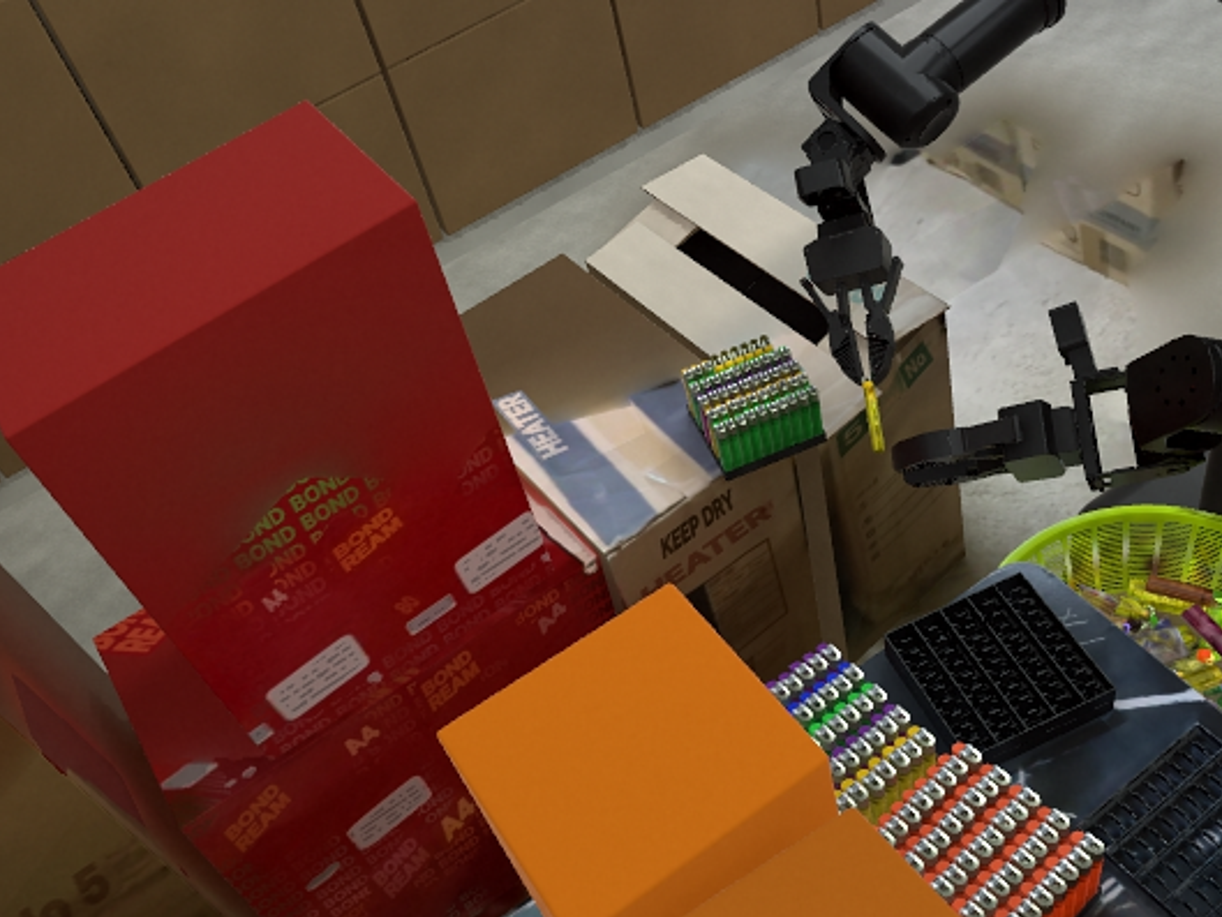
Q: Where along the depth axis is the yellow-green plastic basket located at 1091,520, counting from the camera? A rough figure will do.
A: approx. 1.4m
Q: Distance between the yellow-green plastic basket located at 1091,520 and the empty black tray located at 985,592 please
A rough figure will do.
A: approx. 0.4m
Q: Checking: how far is the empty black tray located at 985,592 from my camera right now? A rough figure will do.
A: approx. 1.0m
